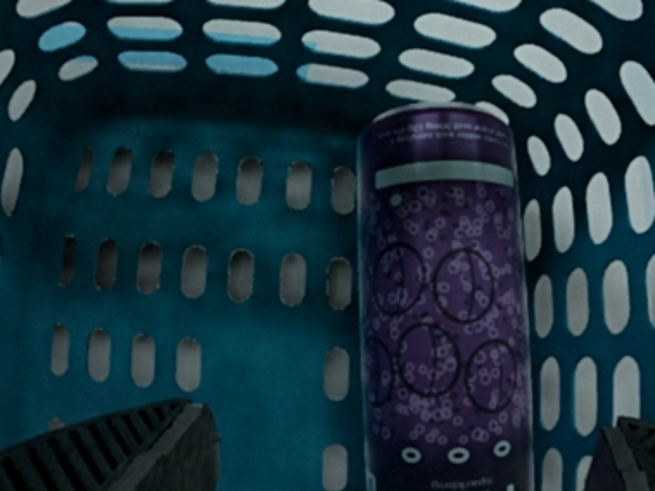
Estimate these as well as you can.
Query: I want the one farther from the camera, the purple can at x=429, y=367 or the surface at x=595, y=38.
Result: surface at x=595, y=38
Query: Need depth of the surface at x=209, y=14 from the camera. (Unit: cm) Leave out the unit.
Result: 14.5
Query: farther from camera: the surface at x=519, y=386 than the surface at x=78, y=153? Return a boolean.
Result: False
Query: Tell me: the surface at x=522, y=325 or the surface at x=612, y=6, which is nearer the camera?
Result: surface at x=522, y=325
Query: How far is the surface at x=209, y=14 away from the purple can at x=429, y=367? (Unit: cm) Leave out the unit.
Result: 12.6
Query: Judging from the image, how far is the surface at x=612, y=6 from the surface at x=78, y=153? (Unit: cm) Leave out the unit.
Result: 29.6
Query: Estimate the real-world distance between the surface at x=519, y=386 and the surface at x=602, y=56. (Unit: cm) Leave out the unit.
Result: 10.5
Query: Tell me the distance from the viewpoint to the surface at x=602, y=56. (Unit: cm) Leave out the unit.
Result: 12.7
